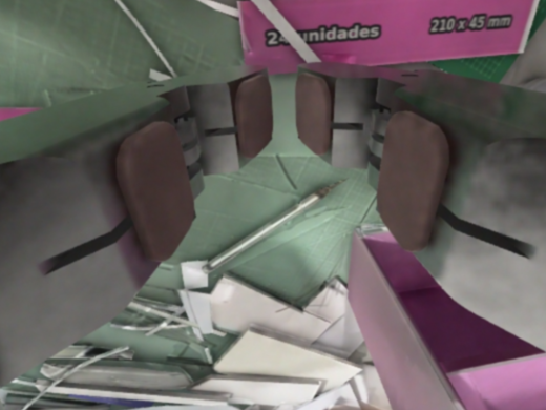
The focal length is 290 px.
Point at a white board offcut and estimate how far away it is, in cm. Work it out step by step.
Location: (260, 395)
Endpoints: (186, 386), (314, 394)
Span in pixels = √((314 - 186)² + (394 - 386)²) = 128 px
Real span ≈ 16.6 cm
Depth = focal length · real span / span in pixels = 290 · 16.6 / 128 = 37.6 cm
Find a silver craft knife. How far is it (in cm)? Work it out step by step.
Location: (229, 254)
Endpoints: (202, 271), (345, 178)
Span in pixels = √((345 - 202)² + (271 - 178)²) = 171 px
Real span ≈ 15.7 cm
Depth = focal length · real span / span in pixels = 290 · 15.7 / 171 = 26.6 cm
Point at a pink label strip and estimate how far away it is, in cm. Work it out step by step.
Location: (505, 13)
Endpoints: (298, 33), (533, 19)
Span in pixels = √((533 - 298)² + (33 - 19)²) = 235 px
Real span ≈ 17.2 cm
Depth = focal length · real span / span in pixels = 290 · 17.2 / 235 = 21.2 cm
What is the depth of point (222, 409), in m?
0.365
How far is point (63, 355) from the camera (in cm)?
29.7
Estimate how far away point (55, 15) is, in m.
0.171
